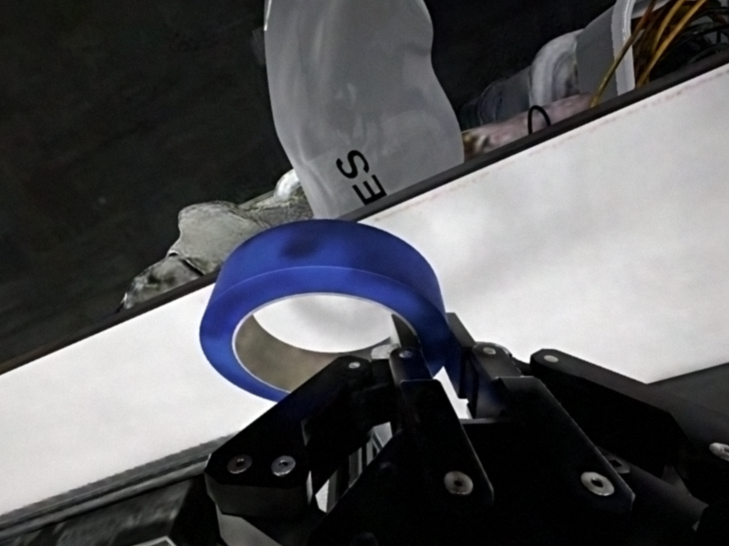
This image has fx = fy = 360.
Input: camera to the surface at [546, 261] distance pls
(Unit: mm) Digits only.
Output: 247
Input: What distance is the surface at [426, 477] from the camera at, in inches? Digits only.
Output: 2.7
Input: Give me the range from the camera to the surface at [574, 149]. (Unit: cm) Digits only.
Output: 22.0
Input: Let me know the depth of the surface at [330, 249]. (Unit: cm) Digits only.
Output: 12.1
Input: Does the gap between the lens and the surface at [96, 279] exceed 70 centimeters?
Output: yep
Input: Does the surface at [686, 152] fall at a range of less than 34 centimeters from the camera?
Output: yep
